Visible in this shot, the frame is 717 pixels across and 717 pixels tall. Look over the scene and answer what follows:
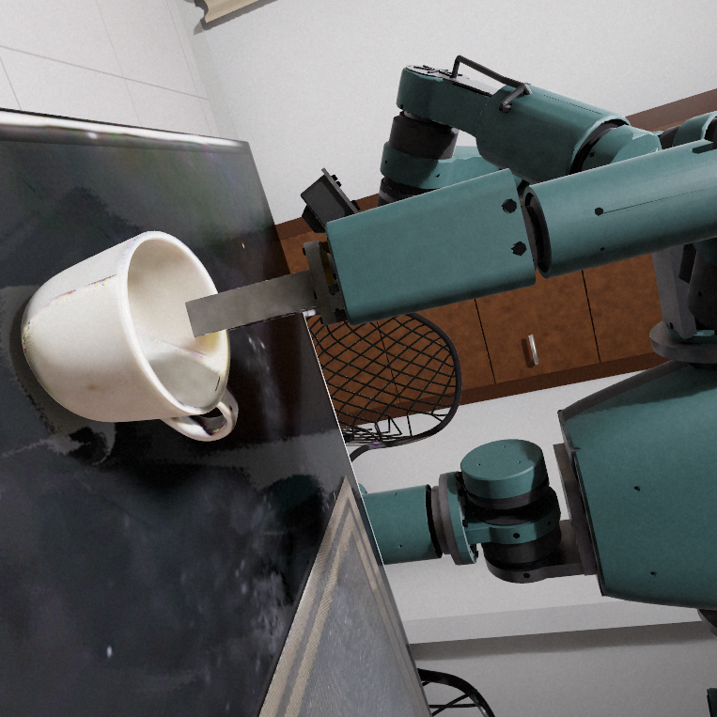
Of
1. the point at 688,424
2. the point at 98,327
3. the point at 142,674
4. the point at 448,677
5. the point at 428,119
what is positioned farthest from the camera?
the point at 448,677

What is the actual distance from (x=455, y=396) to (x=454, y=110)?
1263 mm

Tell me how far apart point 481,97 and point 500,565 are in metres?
0.592

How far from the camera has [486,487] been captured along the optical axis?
73.0 cm

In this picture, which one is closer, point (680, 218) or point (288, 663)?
point (680, 218)

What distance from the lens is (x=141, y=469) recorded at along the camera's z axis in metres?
0.318

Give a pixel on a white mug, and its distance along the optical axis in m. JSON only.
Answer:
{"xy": [109, 337], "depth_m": 0.233}

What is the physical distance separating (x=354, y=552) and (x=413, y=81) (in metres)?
0.454

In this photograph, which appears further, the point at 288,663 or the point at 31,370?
the point at 288,663

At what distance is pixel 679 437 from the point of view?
0.639 metres

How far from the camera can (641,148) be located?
1.135 ft

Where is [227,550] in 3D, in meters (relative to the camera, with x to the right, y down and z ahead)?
(-0.087, 0.127, 0.384)

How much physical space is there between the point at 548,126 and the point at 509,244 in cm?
19.7

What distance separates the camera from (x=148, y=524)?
313 mm

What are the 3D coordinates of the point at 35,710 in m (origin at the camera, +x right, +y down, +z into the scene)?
(-0.128, 0.139, 0.227)

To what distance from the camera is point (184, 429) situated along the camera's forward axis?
1.033ft

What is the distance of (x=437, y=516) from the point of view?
77.1cm

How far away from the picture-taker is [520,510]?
2.455 feet
